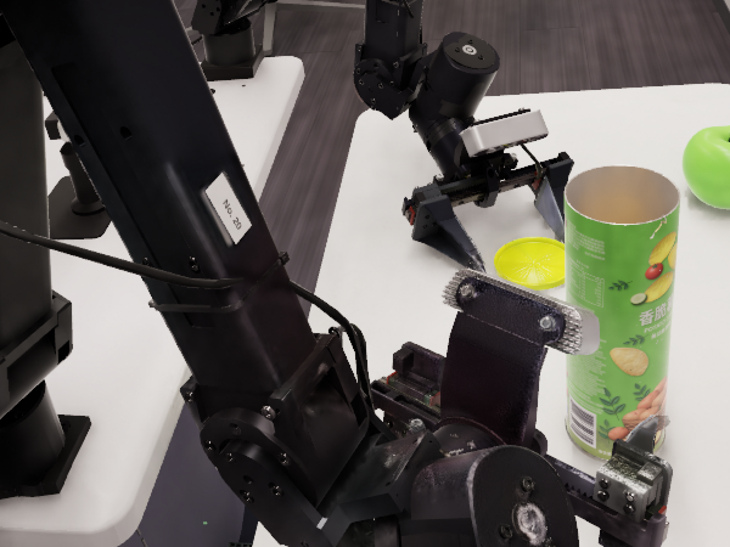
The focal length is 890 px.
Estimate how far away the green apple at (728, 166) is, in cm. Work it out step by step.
True span ≈ 7.9 cm
Opposite edges: (728, 125), (728, 208)
Span in pixels = 208 - 125 = 83 px
Depth = focal length × true span / span in pixels = 890 × 7.9 / 83 = 84.7 cm
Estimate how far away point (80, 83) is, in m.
0.327
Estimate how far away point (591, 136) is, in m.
0.993
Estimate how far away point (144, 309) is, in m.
0.713
